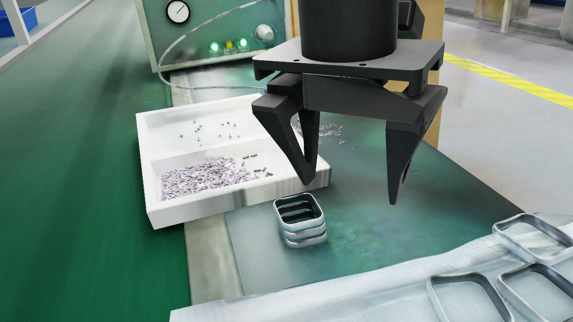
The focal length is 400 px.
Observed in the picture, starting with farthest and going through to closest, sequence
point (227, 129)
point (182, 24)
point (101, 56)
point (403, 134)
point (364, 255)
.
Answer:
1. point (101, 56)
2. point (182, 24)
3. point (227, 129)
4. point (364, 255)
5. point (403, 134)

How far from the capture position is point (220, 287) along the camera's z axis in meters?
0.32

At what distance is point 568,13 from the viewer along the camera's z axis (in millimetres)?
443

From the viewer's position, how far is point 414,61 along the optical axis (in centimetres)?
20.9

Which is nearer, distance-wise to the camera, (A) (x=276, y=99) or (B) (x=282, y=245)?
(A) (x=276, y=99)

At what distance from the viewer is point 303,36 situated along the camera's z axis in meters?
0.23

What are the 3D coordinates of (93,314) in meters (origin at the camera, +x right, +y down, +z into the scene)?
(-0.152, 0.121, 0.321)

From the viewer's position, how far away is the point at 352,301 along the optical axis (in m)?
0.26

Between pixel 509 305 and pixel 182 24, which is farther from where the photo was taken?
pixel 182 24

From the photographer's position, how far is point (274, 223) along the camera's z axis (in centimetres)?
38.5

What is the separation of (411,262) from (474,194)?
0.15 m

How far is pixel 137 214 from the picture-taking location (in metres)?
0.44

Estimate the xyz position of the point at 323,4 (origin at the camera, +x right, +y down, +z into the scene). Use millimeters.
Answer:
(19, -81, 209)

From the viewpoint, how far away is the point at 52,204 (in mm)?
468

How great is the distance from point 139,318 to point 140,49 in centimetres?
102.9

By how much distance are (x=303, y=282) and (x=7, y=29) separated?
1.63 metres

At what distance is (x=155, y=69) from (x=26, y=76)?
16.06 inches

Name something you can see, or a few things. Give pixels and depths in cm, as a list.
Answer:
- long thin cord [233,10]: 68.6 cm
